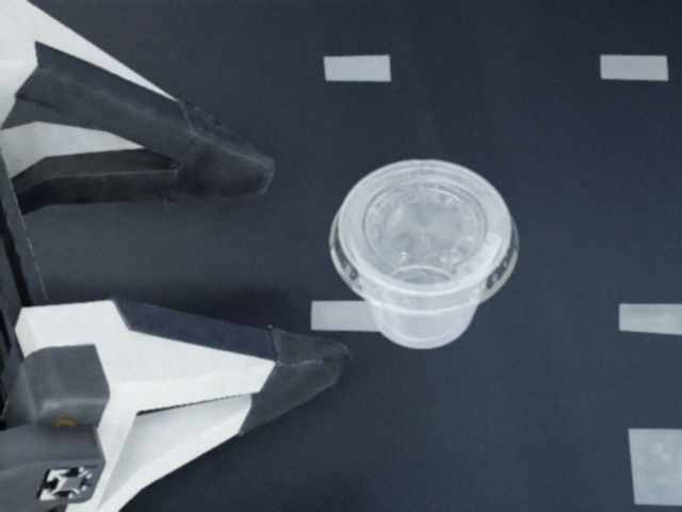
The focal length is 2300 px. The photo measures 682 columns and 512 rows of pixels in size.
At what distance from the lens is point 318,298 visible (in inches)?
23.99

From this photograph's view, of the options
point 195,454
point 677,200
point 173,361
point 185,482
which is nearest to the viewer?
point 173,361

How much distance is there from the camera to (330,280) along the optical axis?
0.613 m

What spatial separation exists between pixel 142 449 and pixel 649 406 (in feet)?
0.456

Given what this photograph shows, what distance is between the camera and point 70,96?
557mm

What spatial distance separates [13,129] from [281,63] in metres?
0.100

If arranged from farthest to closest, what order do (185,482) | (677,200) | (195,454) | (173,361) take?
(677,200)
(185,482)
(195,454)
(173,361)

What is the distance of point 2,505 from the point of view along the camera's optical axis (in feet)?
1.586

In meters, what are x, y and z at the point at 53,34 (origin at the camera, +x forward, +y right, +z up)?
(0.562, -0.070, 0.054)

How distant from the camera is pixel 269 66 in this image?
661mm

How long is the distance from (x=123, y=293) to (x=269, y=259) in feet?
0.132

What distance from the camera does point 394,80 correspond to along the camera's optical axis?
65.7 cm

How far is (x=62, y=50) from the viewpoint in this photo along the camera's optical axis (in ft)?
1.836

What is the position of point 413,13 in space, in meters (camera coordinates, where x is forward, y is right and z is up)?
(0.674, 0.021, 0.071)

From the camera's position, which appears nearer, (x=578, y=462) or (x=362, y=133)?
(x=578, y=462)

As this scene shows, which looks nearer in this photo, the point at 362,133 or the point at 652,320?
the point at 652,320

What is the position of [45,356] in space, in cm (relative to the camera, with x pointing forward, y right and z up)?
(48.7, -6.3, -2.1)

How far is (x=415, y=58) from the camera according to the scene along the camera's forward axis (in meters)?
0.663

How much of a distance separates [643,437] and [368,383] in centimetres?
7.1

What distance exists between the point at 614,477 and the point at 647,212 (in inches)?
3.40

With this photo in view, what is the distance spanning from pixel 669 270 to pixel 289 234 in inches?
4.04

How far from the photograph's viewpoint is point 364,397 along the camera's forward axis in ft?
1.934

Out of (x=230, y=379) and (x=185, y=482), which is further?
(x=185, y=482)
